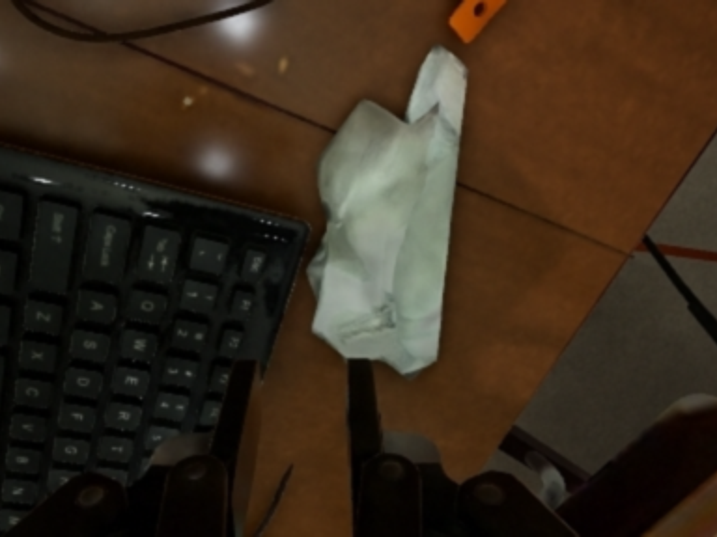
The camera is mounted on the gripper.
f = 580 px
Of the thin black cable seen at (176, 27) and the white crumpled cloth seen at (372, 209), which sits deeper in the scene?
the white crumpled cloth

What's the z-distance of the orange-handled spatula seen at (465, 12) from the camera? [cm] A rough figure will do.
about 23 centimetres

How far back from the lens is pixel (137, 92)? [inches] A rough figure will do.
about 9 inches

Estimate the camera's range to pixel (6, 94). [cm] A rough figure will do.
about 21 centimetres

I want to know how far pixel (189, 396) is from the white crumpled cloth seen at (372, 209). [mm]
about 117 millimetres

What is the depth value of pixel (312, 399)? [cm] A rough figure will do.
about 31 centimetres

